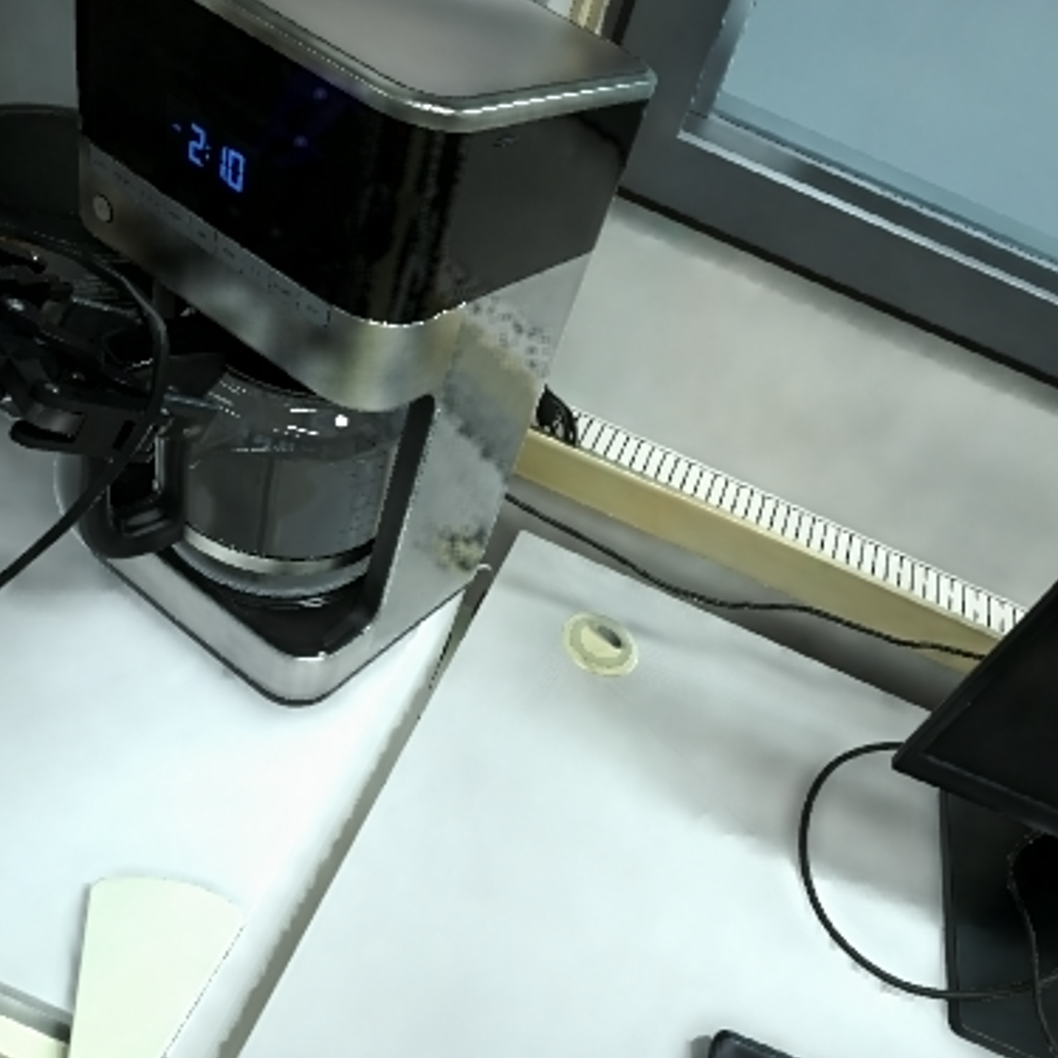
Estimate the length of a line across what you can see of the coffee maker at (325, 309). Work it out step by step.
Physical span ≈ 24.9 cm
Endpoints: (82, 220), (543, 390)
Apparent span = √((543 − 82)² + (390 − 220)²) = 491 px
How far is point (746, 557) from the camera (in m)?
0.851
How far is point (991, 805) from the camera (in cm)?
61.4
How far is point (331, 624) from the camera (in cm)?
55.5
